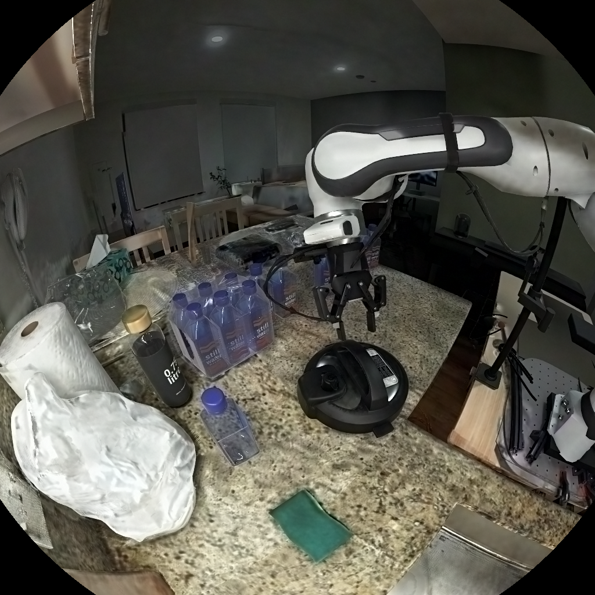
What's the distance from my viewpoint to point 92,436, in inches? Format: JSON
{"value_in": 8.1}
What's the distance from my viewpoint to the white plastic bag located at 137,470, in inches? Format: JSON
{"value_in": 8.7}
What's the distance from my viewpoint to point 42,388, in inches? Format: JSON
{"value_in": 7.0}
What's the distance from my viewpoint to the black cooker lid located at 382,382, in inches? Format: JSON
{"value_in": 16.0}
What's the distance from my viewpoint to the water bottle located at 233,427, in inches? Format: JSON
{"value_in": 11.7}
What's the distance from my viewpoint to point 337,440, in inches? Format: JSON
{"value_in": 15.6}
